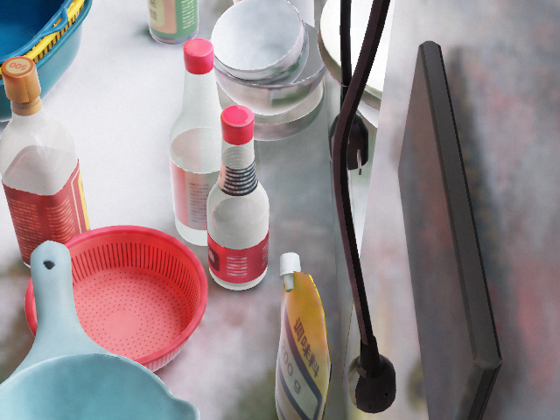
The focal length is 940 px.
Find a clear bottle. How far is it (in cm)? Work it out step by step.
Location: (246, 266)
Endpoints: (206, 212), (268, 212)
Apparent size = 268 - 206 = 62 px
Real size ~ 6.0 cm
Distance from the camera = focal length * real size / apparent size = 940 * 6.0 / 62 = 91.0 cm
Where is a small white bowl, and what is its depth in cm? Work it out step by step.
Location: (255, 30)
Endpoints: (211, 39), (303, 39)
Apparent size = 303 - 211 = 92 px
Real size ~ 10.6 cm
Distance from the camera = focal length * real size / apparent size = 940 * 10.6 / 92 = 108.3 cm
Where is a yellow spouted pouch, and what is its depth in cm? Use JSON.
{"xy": [299, 394], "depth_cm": 79.1}
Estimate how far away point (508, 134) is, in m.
0.312
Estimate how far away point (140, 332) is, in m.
0.932
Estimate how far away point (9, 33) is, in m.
1.214
